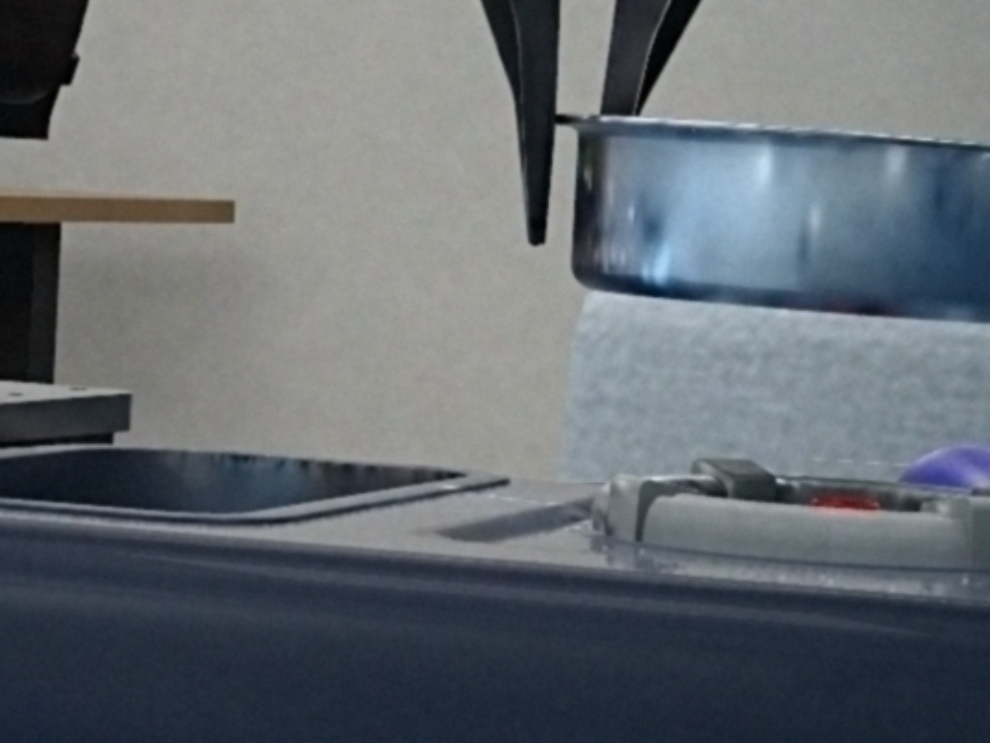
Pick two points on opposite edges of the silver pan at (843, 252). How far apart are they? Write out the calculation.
Real size ≈ 3.1 cm
Edges: (766, 308), (780, 126)
Size in pixels = √((780 − 766)² + (308 − 126)²) = 183 px
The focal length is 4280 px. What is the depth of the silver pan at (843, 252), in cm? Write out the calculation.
Distance from the camera = focal length × real size ÷ size in pixels = 4280 × 3.1 ÷ 183 = 72.5 cm
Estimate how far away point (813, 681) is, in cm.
61.5
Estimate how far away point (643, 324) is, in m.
1.32
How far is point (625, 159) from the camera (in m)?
0.73
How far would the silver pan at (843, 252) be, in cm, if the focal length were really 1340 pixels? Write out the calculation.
Distance from the camera = focal length × real size ÷ size in pixels = 1340 × 3.1 ÷ 183 = 22.7 cm
